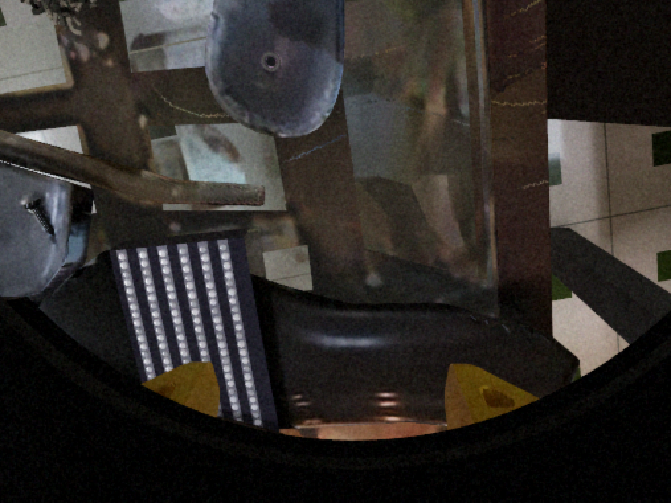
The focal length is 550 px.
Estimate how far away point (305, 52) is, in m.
0.21
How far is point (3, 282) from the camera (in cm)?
23.0
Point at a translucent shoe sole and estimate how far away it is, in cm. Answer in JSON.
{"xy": [266, 80], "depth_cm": 21.9}
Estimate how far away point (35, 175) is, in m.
0.22
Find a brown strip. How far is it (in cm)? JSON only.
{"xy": [69, 159], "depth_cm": 22.7}
